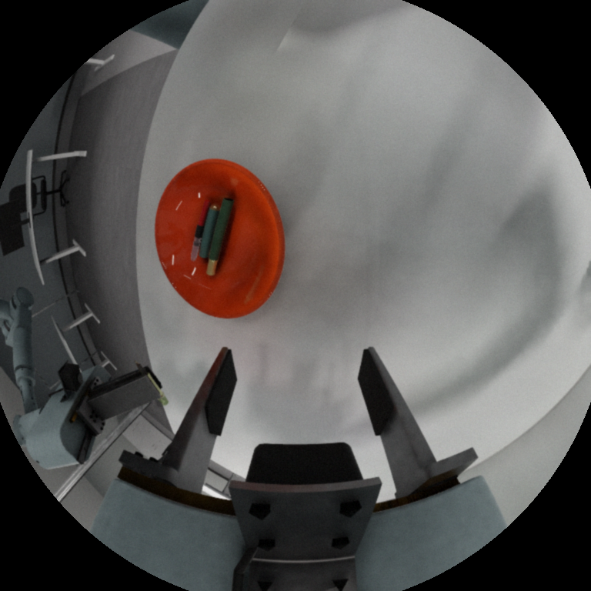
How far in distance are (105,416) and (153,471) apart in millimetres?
192

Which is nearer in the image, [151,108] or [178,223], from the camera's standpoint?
[178,223]

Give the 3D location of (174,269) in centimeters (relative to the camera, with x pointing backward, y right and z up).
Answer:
(-21.8, -13.8, 2.9)

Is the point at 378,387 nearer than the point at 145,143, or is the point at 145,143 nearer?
the point at 378,387

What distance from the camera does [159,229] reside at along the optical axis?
0.20 meters

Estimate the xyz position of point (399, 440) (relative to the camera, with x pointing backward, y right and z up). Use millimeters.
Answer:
(-78, 49, -68)

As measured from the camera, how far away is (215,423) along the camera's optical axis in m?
0.10

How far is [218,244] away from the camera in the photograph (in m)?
0.20

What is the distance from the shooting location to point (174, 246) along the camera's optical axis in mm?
215

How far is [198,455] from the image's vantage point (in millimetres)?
75

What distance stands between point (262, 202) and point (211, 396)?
0.488 ft

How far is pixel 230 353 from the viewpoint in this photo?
134 mm

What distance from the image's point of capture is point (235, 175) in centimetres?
15.6

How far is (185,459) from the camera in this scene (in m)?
0.06

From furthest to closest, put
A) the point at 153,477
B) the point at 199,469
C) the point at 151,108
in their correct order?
the point at 151,108 → the point at 199,469 → the point at 153,477

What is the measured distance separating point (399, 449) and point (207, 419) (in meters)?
0.10

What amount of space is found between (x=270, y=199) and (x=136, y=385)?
211mm
